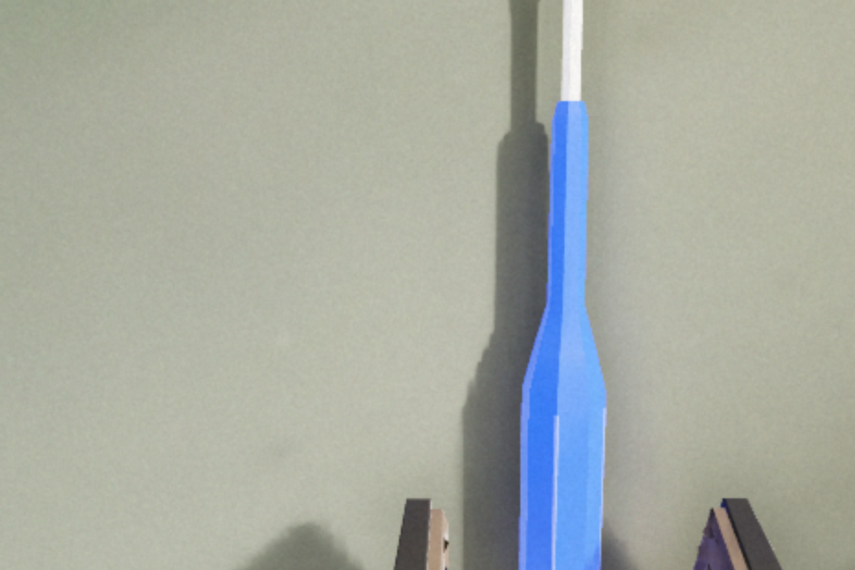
Tell me the along-axis distance from the gripper's tips to the spot at (550,330). Measure in cm. A rough figure will do.
Something like 2 centimeters.
Straight-line distance, gripper fingertips to the spot at (569,122) in cm? A rough figure will do.
Something like 7 centimeters.
Looking at this frame, how far are the fingertips from the spot at (570,269) in cm? A rough figure will do.
roughly 5 centimeters
am I lined up on the spot at (550,330) to within 1 centimeter
True or false?
False
